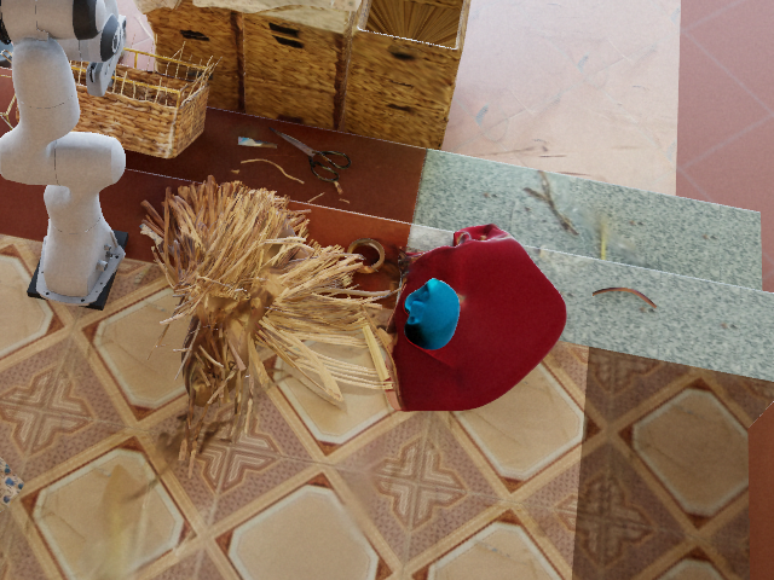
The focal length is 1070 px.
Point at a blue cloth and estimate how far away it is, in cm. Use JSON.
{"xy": [428, 311], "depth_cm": 238.3}
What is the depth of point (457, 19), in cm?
299.1
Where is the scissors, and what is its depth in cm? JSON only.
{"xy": [292, 140], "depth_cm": 286.7}
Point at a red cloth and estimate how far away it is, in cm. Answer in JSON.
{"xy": [523, 331], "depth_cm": 241.5}
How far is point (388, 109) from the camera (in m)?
2.938
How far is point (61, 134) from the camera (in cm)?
205.9
